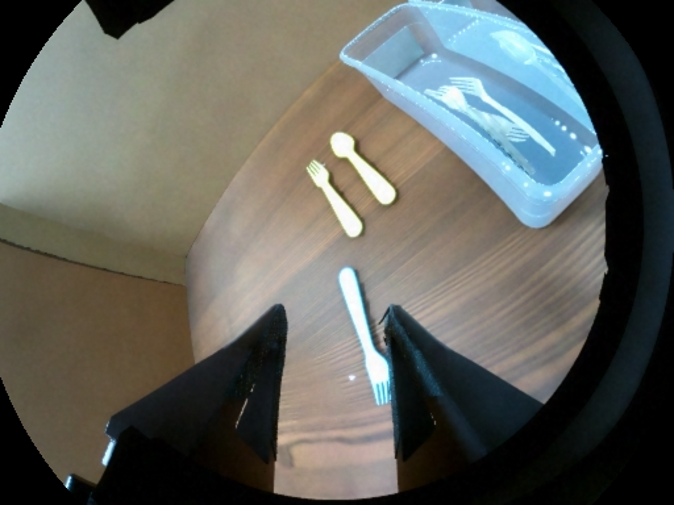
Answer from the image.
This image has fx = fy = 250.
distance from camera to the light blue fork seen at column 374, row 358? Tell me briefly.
Looks like 238 mm.
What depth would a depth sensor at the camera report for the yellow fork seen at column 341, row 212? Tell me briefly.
Roughly 309 mm from the viewpoint.
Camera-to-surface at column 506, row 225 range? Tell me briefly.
Looks like 189 mm.
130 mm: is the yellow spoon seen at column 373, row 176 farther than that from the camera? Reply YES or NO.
YES
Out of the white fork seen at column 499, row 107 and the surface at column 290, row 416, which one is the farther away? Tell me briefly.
Farther: the surface at column 290, row 416
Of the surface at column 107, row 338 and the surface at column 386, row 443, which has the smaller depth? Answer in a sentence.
The nearer one is the surface at column 386, row 443.
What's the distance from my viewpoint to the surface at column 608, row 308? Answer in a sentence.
It's about 8 mm away.
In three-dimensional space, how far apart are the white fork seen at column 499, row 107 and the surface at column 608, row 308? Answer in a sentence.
It comes to 272 mm.
